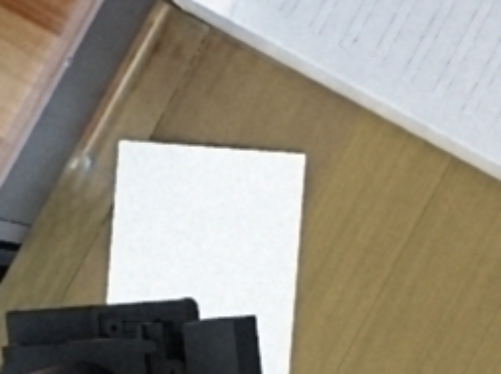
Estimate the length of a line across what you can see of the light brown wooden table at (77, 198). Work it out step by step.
Actual size ~ 3.8 cm
Edge pixels: (54, 186), (108, 215)
Size in pixels = sqrt((108 - 54)**2 + (215 - 186)**2) = 61 px
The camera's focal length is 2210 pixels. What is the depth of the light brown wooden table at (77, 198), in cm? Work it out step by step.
Depth = focal length * actual size / size in pixels = 2210 * 3.8 / 61 = 137.7 cm
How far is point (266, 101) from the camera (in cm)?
135.7
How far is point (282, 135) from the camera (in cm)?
135.6
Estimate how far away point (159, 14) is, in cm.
135.6
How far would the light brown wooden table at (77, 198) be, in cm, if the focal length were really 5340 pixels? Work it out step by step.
Depth = focal length * actual size / size in pixels = 5340 * 3.8 / 61 = 332.7 cm
